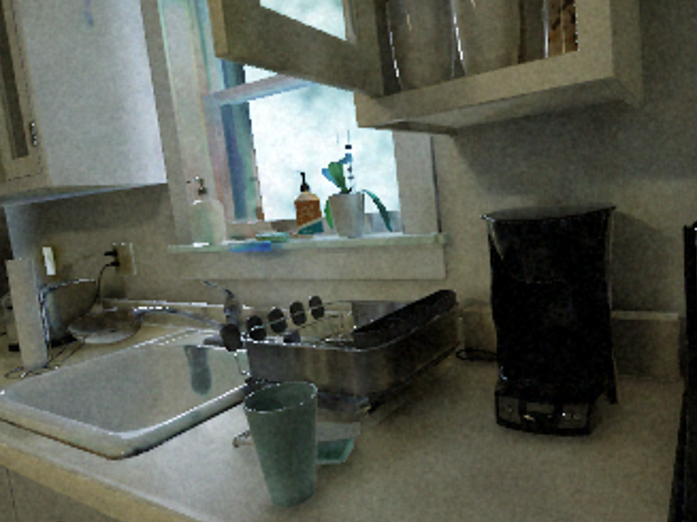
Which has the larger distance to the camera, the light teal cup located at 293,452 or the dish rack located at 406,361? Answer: The dish rack
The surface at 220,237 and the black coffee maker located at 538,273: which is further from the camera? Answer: The surface at 220,237
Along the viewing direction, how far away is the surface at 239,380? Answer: 50.4 inches
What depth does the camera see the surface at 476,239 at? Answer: 40.1 inches
